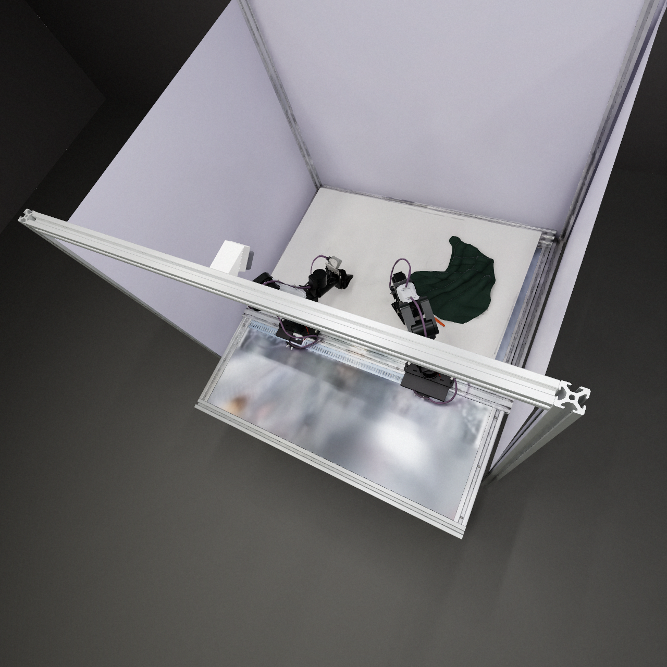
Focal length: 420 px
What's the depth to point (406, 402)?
Around 1.66 meters.
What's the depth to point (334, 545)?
Around 2.22 meters.
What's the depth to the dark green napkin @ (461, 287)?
Around 1.79 meters.
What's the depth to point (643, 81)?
Around 2.17 meters.
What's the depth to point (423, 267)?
Around 1.88 meters.
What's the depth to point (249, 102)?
Around 1.64 meters.
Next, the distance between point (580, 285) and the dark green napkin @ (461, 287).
Around 1.10 meters.
